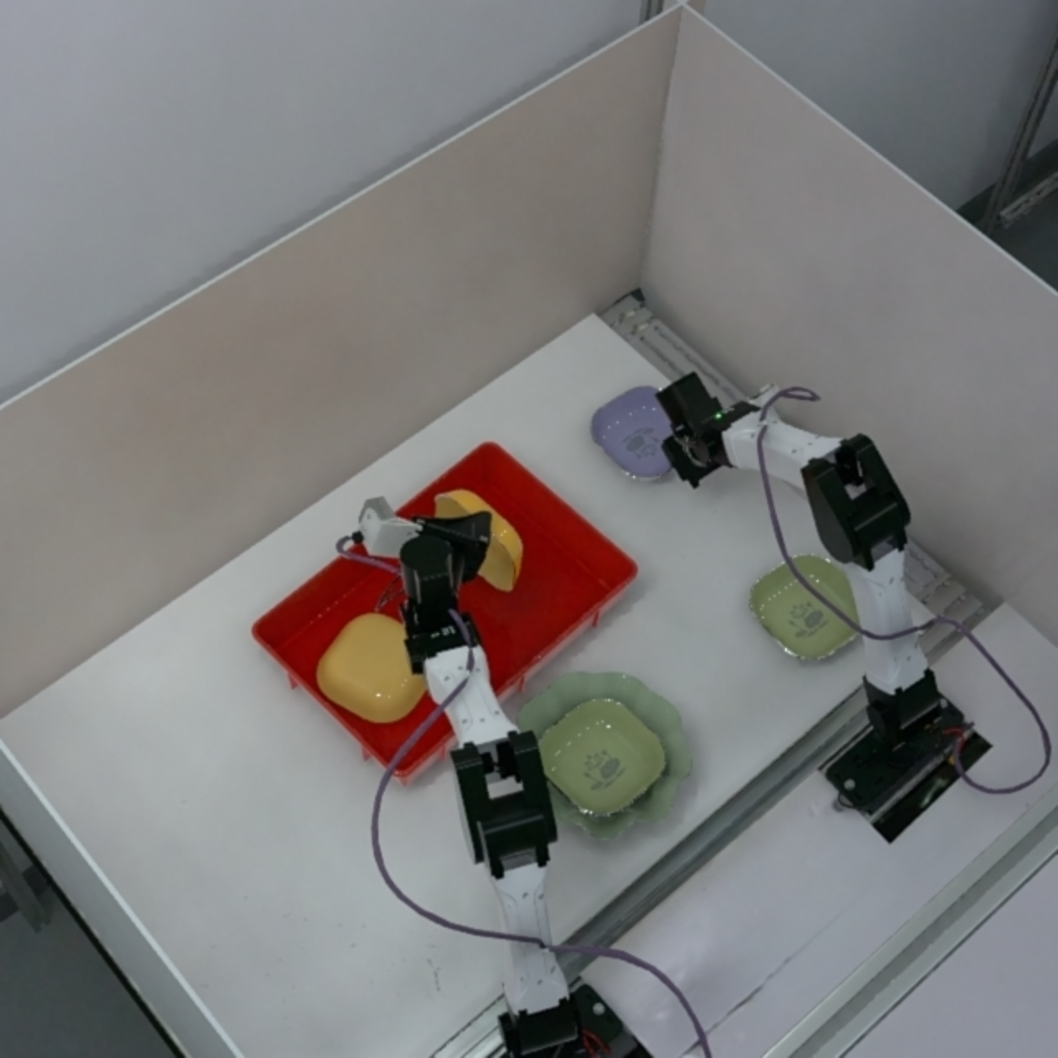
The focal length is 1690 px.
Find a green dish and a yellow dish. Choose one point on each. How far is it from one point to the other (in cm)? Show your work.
Green dish: at (576, 748), depth ≈ 215.3 cm
Yellow dish: at (381, 663), depth ≈ 218.2 cm
Gap in the image plane ≈ 27.3 cm
Depth gap = 218.2 - 215.3 = 2.9 cm
Straight-line distance = √(gap in the image plane² + depth gap²) = √(27.3² + 2.9²) = 27.5 cm
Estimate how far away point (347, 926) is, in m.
2.038
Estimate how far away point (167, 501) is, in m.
2.095
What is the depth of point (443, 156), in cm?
199.6
